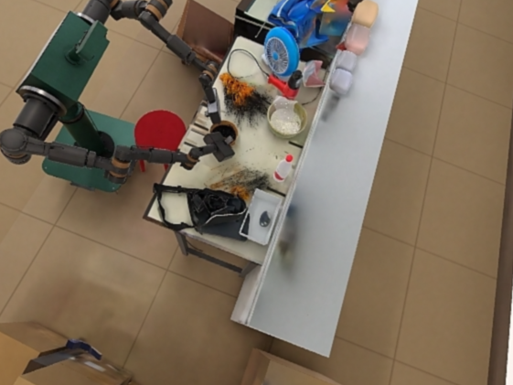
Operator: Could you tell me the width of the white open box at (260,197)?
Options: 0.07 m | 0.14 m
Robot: 0.14 m
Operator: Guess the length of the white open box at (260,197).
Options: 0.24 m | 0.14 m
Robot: 0.24 m
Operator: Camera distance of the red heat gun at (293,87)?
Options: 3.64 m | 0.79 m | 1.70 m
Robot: 1.70 m
